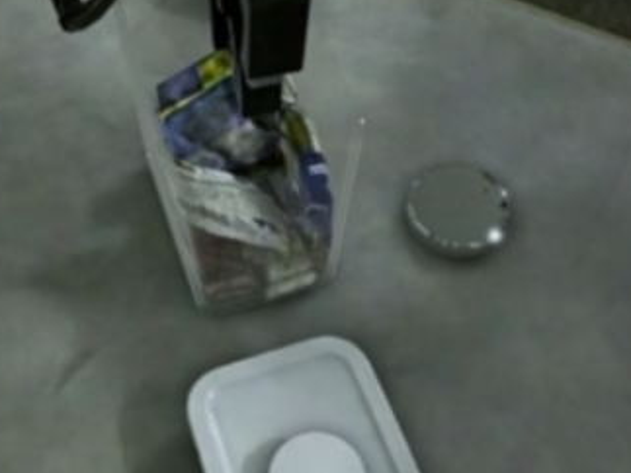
Query: Tell me how far into the scene the round silver lid at pixel [469, 198] sits, measured from the camera. (in metres) Format: JSON
Result: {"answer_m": 0.712}
Query: Depth estimate for the spot at [30, 323], please. (in metres) Format: JSON
Result: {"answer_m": 0.665}
Query: At what distance from the camera does the spot at [563, 190] appear, in metres? Format: JSON
Result: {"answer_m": 0.734}
Query: Tell me how far into the scene the spot at [145, 364] sits, measured from the camera. (in metres) Format: JSON
Result: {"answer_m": 0.655}
Query: What's the depth to the spot at [317, 378], in metres? Format: JSON
Result: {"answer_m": 0.623}
